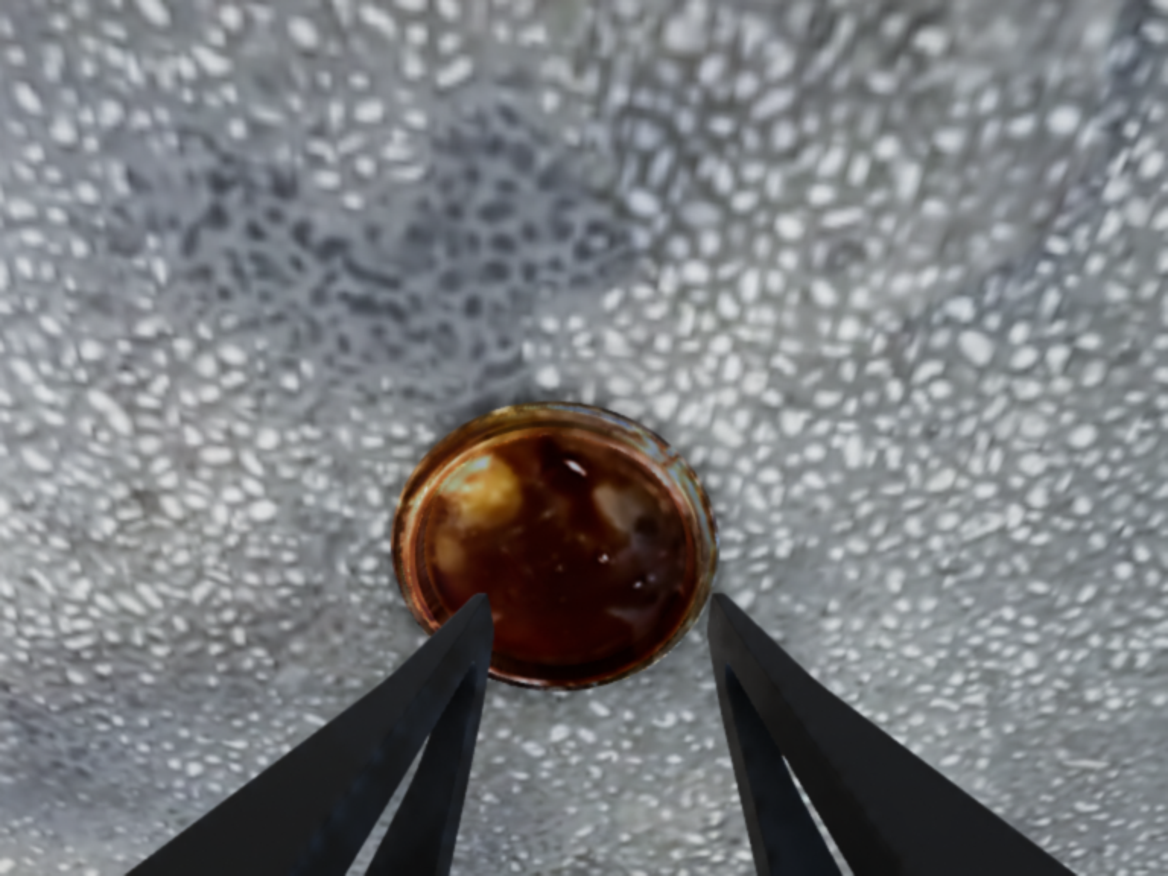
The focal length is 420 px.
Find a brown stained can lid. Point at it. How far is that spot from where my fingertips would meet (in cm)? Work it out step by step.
Where the fingertips would meet: pixel (599, 612), depth ≈ 10.5 cm
Brown stained can lid: pixel (540, 540), depth ≈ 13.8 cm
Ahead = object depth - fingertip depth = 13.8 - 10.5 = 3.3 cm
Right of the fingertips ≈ -1.8 cm
Down from the fingertips ≈ -1.0 cm
Total distance = √(ahead² + right² + down²) = √(3.3² + (-1.8)² + (-1.0)²) = 3.9 cm
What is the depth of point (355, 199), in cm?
11.3
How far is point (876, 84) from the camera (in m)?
0.10
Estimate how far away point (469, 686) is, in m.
0.09
